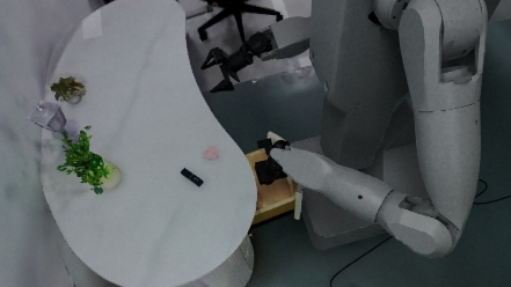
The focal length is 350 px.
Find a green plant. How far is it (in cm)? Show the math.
Pixel: (103, 179)
Endpoints: (68, 148), (121, 181)
Size in the image = sqrt((121 - 68)^2 + (181 - 148)^2) = 62 px
Actual size ≈ 17.4 cm
Distance from the camera = focal length * actual size / size in the image = 350 * 17.4 / 62 = 98.2 cm
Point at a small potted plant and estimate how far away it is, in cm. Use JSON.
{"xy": [65, 90], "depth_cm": 118.0}
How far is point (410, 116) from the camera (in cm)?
123.0
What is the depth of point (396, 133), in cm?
129.9
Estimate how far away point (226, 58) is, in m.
1.113
